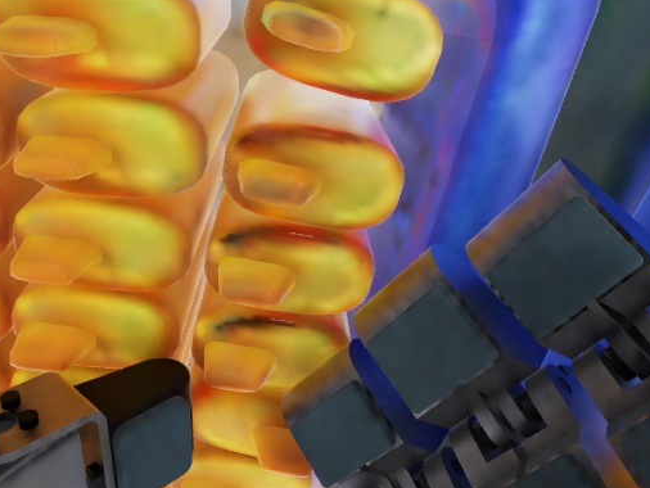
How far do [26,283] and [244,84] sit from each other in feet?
0.30

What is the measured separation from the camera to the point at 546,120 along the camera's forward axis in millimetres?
130

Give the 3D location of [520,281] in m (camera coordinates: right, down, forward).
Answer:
(0.035, 0.007, 0.112)

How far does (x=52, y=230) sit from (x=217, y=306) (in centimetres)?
4.4

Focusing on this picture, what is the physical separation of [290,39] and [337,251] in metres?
0.05

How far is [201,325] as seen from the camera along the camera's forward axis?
0.15 m

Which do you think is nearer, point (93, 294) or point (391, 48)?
point (391, 48)

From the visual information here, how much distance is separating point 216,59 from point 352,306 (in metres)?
0.08

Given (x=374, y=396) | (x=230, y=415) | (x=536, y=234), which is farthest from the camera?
(x=230, y=415)

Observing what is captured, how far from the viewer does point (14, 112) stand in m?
0.13

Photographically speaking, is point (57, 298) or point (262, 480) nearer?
point (57, 298)

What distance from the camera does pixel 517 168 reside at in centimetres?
13.4

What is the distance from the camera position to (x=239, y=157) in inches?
5.27

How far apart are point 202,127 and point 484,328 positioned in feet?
0.24

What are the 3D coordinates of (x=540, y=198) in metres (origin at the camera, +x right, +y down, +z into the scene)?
(0.039, -0.008, 0.113)

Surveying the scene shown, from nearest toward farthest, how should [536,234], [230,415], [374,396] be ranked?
[536,234] < [374,396] < [230,415]

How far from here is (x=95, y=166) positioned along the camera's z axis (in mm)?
125

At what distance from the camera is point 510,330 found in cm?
12.7

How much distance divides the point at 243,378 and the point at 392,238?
55mm

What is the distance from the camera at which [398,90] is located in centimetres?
13.1

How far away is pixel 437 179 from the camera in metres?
0.14

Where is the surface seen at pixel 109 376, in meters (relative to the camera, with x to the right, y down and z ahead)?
(-0.050, 0.031, 0.140)
